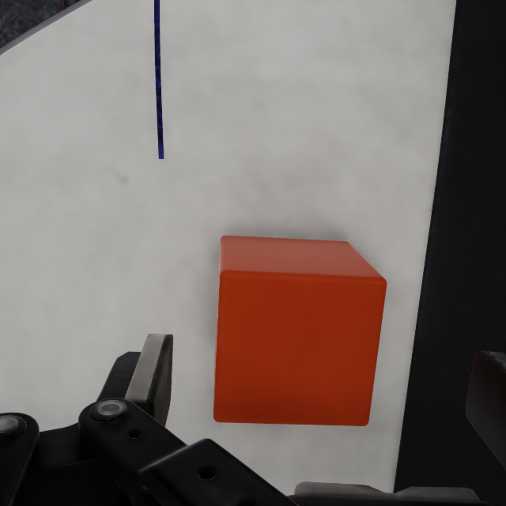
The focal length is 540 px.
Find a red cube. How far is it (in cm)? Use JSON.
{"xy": [328, 329], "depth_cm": 16.0}
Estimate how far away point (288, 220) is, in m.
0.203
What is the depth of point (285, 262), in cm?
16.9
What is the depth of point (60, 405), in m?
0.217
